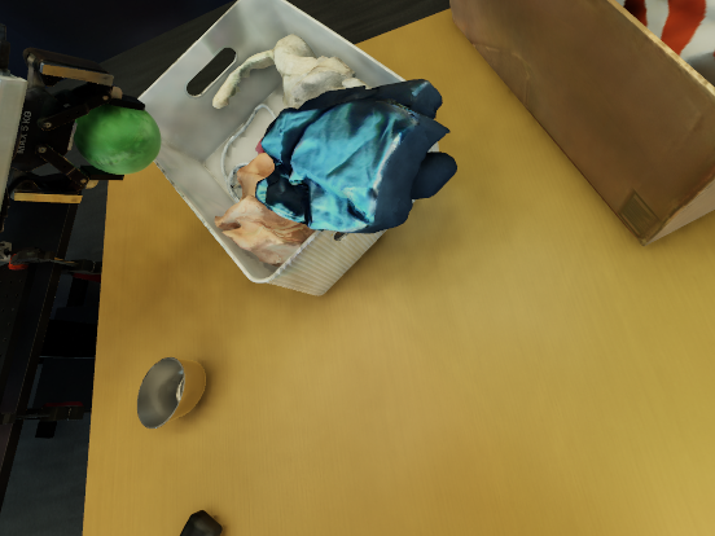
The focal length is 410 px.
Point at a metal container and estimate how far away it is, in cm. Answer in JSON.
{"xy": [180, 379], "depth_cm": 62.2}
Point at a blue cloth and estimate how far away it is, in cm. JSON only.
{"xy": [346, 168], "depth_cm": 40.0}
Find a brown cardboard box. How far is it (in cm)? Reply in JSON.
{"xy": [525, 7], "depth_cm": 44.1}
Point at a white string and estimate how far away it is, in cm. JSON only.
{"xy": [228, 184], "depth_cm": 68.5}
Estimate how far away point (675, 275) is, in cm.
48.1
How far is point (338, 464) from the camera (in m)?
0.523
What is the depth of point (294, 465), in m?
0.538
